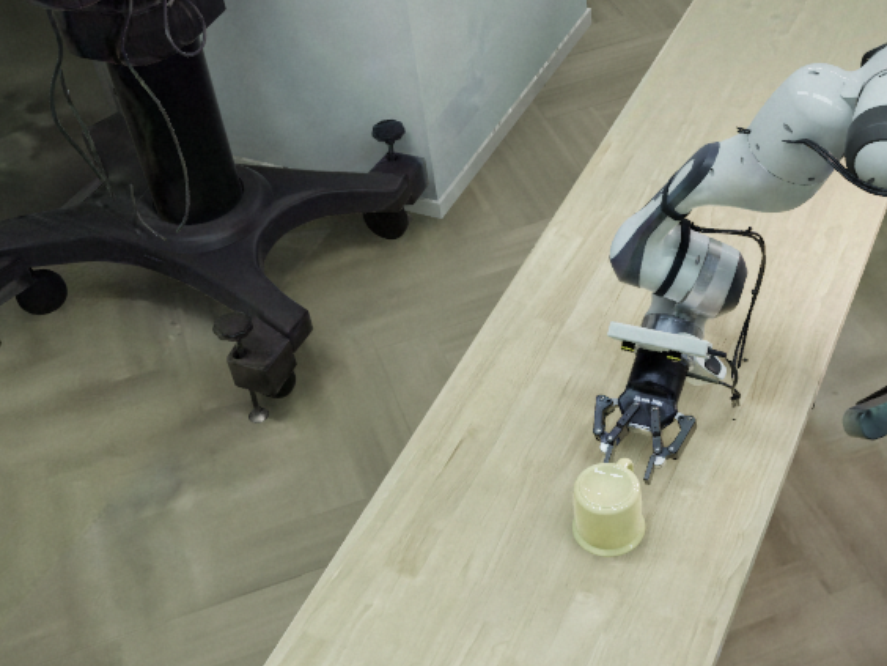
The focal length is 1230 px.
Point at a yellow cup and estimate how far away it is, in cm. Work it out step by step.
Location: (595, 521)
Edge pixels: (608, 462), (608, 556)
Size in the image = 556 - 462 = 94 px
Real size: about 12.1 cm
Distance = focal length * real size / size in the image = 1230 * 12.1 / 94 = 158.3 cm
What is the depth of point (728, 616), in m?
1.514
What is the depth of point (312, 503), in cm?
260.4
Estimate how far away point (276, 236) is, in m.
2.944
